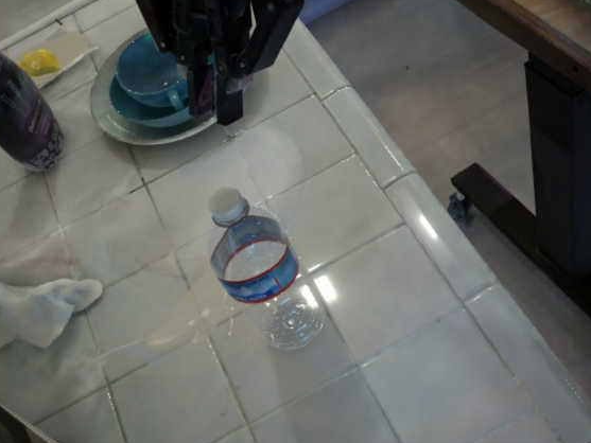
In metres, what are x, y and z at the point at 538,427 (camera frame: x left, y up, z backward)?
(-0.195, -0.166, -0.640)

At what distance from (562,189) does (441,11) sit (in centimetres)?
105.9

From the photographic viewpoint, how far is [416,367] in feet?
2.29

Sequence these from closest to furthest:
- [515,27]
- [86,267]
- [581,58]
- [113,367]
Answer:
1. [113,367]
2. [86,267]
3. [581,58]
4. [515,27]

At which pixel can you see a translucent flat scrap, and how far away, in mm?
(194,339), 774 mm

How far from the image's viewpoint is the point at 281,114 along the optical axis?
3.029 feet

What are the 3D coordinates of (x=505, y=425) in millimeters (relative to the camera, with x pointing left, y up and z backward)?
(-171, -166, -649)

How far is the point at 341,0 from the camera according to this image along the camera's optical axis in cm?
241.7

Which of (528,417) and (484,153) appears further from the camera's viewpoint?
(484,153)

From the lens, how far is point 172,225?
87.2 centimetres

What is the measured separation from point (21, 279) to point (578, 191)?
93.1cm

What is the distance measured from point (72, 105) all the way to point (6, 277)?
26.3cm

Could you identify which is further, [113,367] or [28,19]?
[28,19]

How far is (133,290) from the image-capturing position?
83.5cm

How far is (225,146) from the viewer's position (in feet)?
3.02

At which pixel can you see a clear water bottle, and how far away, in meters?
(282, 284), 0.657 meters

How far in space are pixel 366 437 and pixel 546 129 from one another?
797mm

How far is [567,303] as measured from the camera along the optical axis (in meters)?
1.68

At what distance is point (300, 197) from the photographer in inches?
33.25
